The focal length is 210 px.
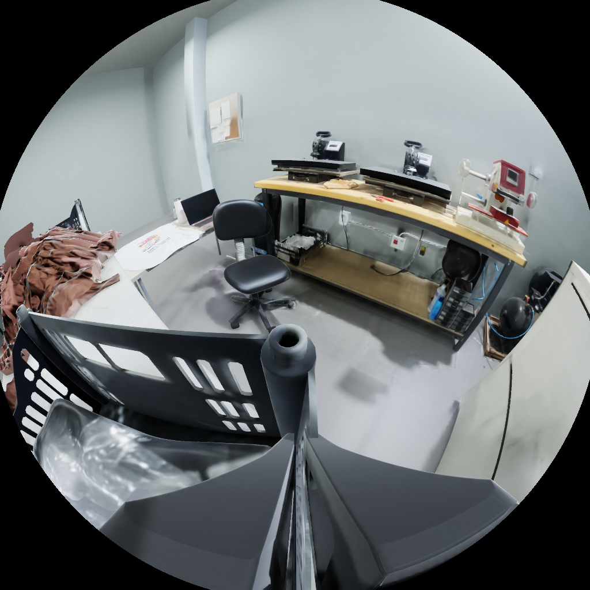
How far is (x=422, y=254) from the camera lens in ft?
5.418

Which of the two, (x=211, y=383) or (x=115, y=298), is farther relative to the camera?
(x=115, y=298)

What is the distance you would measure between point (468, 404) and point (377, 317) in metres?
0.936

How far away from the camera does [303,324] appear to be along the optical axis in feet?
4.935

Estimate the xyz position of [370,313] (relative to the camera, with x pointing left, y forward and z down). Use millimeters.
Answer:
(-590, 1583, 142)

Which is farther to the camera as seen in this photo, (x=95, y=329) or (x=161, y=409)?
(x=161, y=409)

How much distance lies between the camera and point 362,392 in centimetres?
109.2

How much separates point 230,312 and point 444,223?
61.89 inches

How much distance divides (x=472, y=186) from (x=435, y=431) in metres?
1.729

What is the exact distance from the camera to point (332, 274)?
1.694 m

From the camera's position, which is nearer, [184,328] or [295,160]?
[295,160]

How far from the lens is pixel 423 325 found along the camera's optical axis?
57.69 inches

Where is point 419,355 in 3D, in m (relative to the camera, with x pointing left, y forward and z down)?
(-0.866, 1.259, 0.420)

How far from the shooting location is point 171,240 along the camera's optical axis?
4.175 feet

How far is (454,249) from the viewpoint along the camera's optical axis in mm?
1198

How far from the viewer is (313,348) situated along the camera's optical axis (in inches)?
3.13

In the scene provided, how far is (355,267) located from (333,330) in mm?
634
